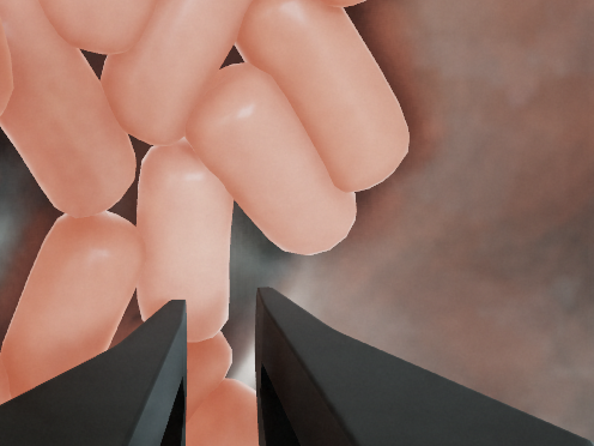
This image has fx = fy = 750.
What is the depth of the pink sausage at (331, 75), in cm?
12.6
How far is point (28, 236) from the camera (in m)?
0.140
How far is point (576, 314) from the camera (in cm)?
12.4
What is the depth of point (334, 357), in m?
0.081
